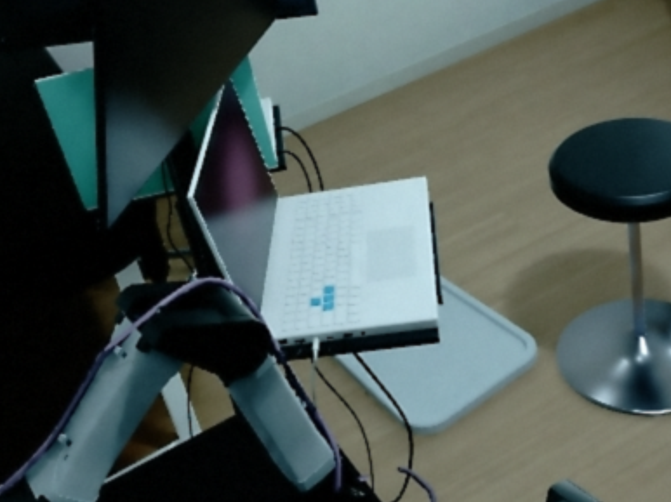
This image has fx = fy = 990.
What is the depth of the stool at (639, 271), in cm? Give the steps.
Real size ~ 65.0 cm
Opposite edges: (632, 118), (646, 414)
Apparent size = sqrt((646 - 632)**2 + (414 - 118)**2) = 296 px
Distance = focal length * real size / apparent size = 990 * 65.0 / 296 = 217.4 cm
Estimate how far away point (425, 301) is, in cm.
134.7
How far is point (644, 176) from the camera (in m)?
1.945
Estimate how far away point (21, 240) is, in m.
1.926
